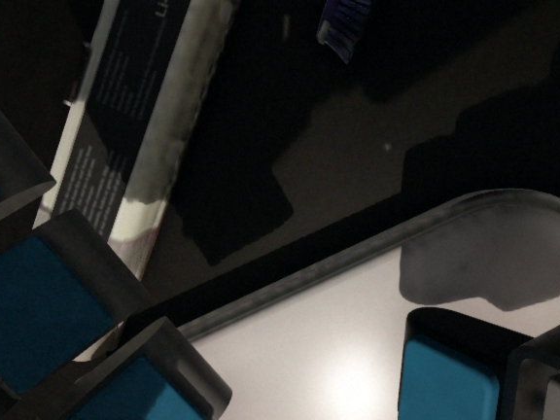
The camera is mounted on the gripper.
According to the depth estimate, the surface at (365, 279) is 11.7 cm from the camera.
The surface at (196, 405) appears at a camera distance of 8.3 cm.
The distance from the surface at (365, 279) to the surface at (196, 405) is 6.0 cm.
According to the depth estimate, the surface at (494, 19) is 13.0 cm from the camera.
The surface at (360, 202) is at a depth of 14.7 cm.
